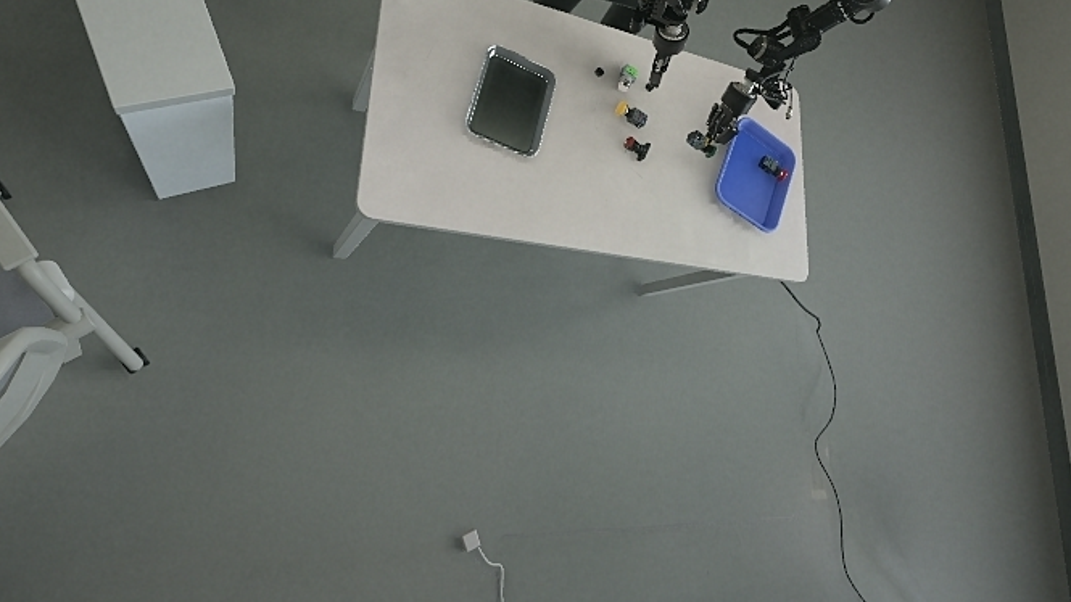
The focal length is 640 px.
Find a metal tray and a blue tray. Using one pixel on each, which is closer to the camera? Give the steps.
Metal tray: at (503, 97), depth ≈ 146.1 cm
Blue tray: at (752, 139), depth ≈ 179.1 cm
Comparison: 146.1 < 179.1
Closer: metal tray
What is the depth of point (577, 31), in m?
1.597
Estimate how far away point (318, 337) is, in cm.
186.3
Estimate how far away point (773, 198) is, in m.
1.775
